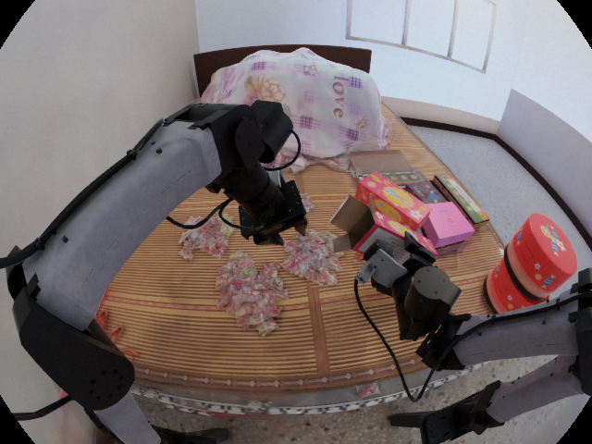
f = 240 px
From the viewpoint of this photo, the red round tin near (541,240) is 321 millimeters away.
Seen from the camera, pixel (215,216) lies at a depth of 731 millimeters.
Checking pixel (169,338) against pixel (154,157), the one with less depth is pixel (154,157).
